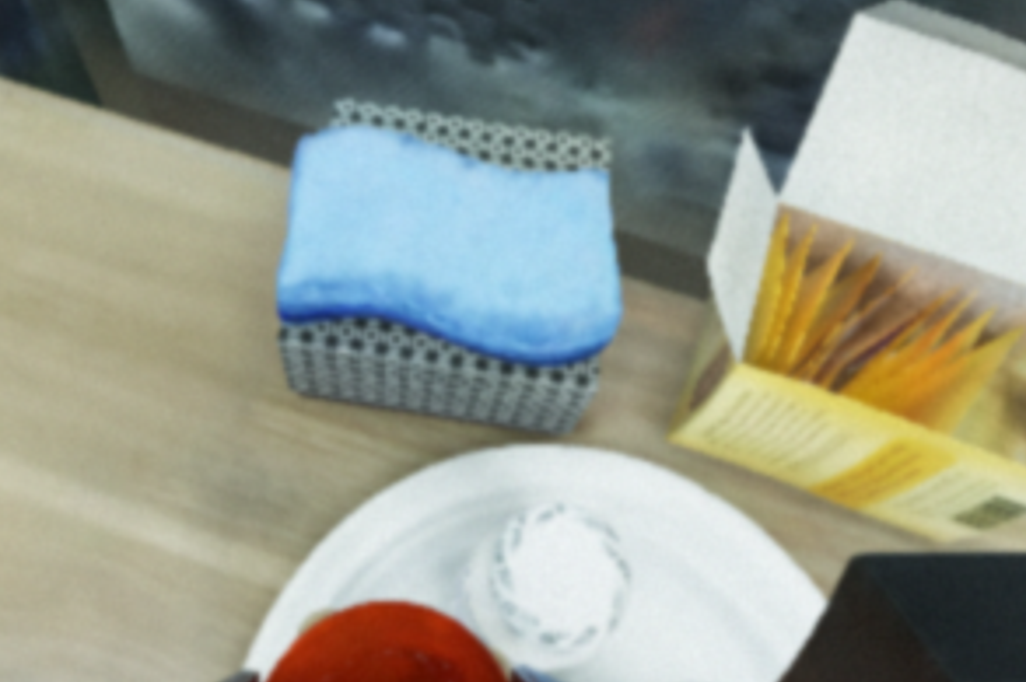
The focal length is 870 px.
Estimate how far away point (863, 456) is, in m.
0.30
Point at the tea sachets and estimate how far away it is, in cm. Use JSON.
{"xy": [908, 382], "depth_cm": 29.9}
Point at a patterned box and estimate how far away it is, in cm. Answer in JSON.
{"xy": [355, 347], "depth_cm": 29.4}
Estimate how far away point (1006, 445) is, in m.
0.32
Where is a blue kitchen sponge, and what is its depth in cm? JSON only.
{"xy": [495, 232], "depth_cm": 29.2}
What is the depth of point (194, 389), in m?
0.35
